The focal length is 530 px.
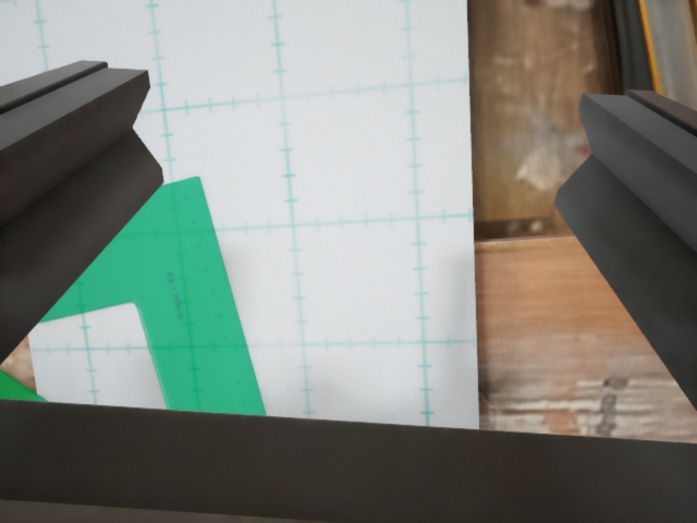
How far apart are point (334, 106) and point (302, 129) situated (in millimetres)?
15

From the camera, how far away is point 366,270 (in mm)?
211

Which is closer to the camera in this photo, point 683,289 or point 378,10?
point 683,289

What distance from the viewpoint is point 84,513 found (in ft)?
0.066

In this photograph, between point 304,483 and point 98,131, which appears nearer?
point 304,483

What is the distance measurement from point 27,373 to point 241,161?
0.484 feet

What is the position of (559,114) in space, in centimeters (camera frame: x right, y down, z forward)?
(8.1, -5.6, 20.4)

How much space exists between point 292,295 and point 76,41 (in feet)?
0.443

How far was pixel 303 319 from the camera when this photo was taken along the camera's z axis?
219mm

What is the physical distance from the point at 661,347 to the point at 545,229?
15.5 centimetres

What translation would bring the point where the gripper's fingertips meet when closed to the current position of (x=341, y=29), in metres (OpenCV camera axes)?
(-0.005, -0.058, 0.090)

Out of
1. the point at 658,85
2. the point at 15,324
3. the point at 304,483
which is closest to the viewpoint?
the point at 304,483

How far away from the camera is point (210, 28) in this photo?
0.676 ft

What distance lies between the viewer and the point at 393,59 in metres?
0.197

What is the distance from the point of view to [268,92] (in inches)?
8.12

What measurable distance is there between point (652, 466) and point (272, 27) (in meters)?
0.208

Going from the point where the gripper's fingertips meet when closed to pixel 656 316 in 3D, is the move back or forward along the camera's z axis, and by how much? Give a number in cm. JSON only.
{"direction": "back", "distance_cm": 4.2}

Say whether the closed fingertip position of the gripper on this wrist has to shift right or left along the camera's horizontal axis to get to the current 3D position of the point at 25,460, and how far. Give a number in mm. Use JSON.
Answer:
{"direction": "left", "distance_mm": 16}

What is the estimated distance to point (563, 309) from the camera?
20.6cm

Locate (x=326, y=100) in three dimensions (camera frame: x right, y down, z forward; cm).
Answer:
(-0.9, -6.1, 20.3)

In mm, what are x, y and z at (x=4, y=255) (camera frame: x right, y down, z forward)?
(-41, -1, 63)

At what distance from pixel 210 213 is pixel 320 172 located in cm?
4.9

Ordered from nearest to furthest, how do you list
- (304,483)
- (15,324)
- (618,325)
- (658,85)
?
1. (304,483)
2. (15,324)
3. (658,85)
4. (618,325)

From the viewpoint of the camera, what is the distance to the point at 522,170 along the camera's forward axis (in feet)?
0.688

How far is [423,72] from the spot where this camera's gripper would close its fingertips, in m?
0.100

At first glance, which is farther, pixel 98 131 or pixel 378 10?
pixel 378 10

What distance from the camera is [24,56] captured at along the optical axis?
8.67 inches
